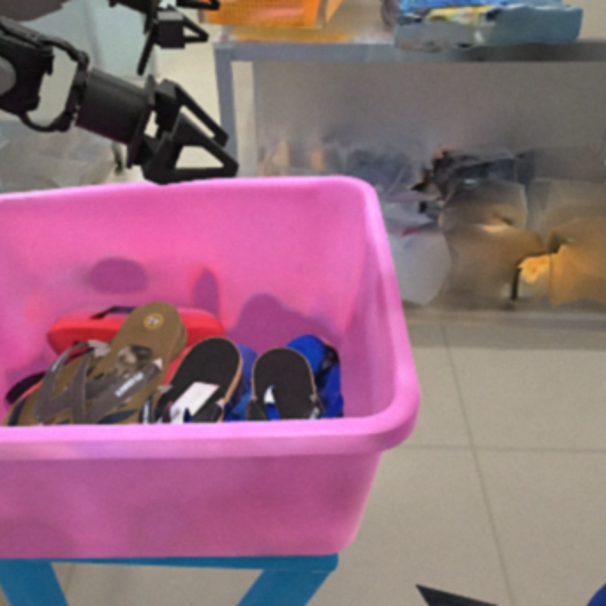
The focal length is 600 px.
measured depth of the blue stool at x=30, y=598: 70.6 centimeters.
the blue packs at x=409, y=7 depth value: 107.3 centimeters.
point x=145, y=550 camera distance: 61.8 centimeters.
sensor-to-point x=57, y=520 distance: 56.0 centimeters.
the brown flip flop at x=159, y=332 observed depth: 75.4 centimeters.
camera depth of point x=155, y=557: 65.0 centimeters.
